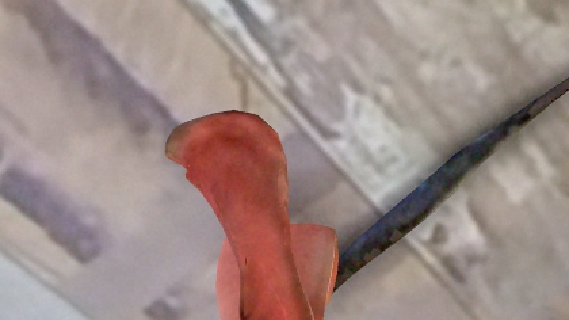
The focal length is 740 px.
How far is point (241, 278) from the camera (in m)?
0.20
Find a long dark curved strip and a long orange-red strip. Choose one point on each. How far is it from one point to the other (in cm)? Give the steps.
Long dark curved strip: pixel (361, 254), depth ≈ 38.6 cm
Long orange-red strip: pixel (228, 151), depth ≈ 21.0 cm
Offset across the image ≈ 6.7 cm
Depth offset = 38.6 - 21.0 = 17.6 cm
Total distance = √(offset across the image² + depth offset²) = √(6.7² + 17.6²) = 18.8 cm
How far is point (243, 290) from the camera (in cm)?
20.6
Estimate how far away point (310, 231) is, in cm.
34.4
